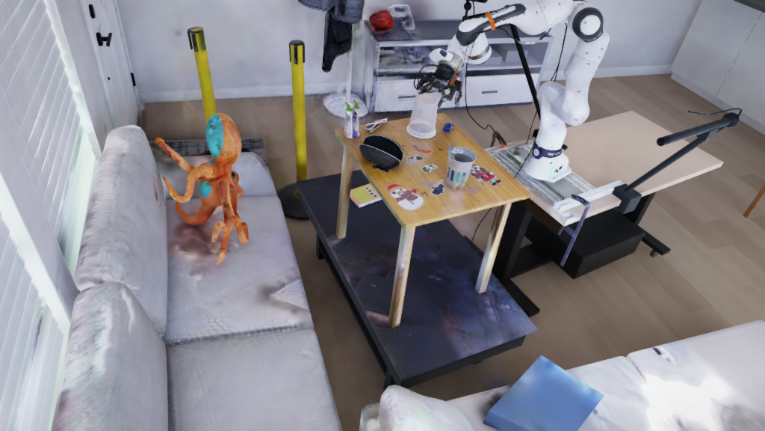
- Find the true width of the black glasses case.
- 11 centimetres.
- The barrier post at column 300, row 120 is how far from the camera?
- 276 centimetres.
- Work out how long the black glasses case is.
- 17 centimetres.
